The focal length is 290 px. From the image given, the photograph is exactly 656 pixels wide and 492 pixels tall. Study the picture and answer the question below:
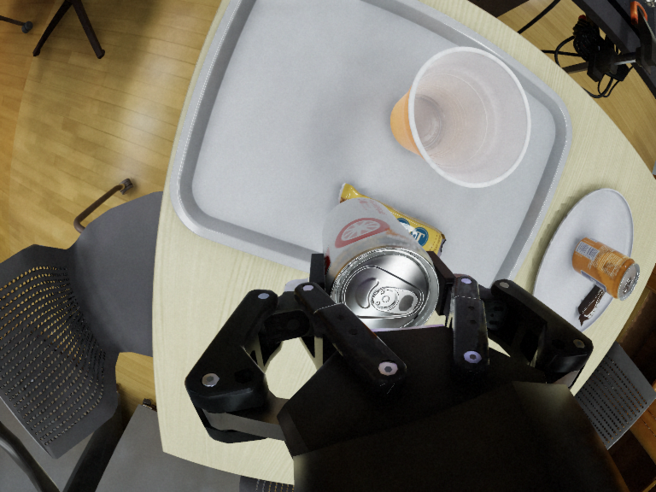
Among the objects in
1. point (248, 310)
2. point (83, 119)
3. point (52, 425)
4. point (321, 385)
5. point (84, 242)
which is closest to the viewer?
point (321, 385)

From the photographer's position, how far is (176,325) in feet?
1.13

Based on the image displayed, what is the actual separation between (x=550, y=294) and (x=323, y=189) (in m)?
0.37

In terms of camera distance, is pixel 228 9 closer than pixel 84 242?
Yes

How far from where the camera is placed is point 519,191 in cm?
29.3

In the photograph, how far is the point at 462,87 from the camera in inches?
7.74

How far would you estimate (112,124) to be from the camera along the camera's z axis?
2.826 feet

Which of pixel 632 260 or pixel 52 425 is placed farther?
pixel 52 425

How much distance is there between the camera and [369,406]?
0.220ft

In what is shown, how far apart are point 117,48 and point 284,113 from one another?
1134 millimetres

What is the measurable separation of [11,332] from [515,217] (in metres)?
0.91

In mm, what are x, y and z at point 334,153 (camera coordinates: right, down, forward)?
(6, -90, 275)

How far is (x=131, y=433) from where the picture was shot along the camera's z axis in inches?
42.82

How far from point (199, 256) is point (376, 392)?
0.29 m

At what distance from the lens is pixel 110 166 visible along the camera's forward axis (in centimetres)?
91.8

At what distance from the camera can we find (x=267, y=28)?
0.742 ft

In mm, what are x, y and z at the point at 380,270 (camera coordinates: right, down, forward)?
(24, 11, 132)
